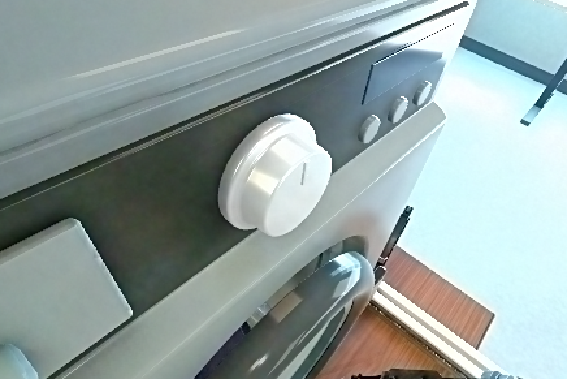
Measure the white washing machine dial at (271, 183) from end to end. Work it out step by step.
Real size ~ 4.9 cm
Endpoints: (241, 229), (310, 125)
Size in the image = sqrt((310 - 241)**2 + (229 - 125)**2) = 125 px
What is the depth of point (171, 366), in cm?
14.1
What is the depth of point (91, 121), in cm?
7.9
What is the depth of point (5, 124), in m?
0.064
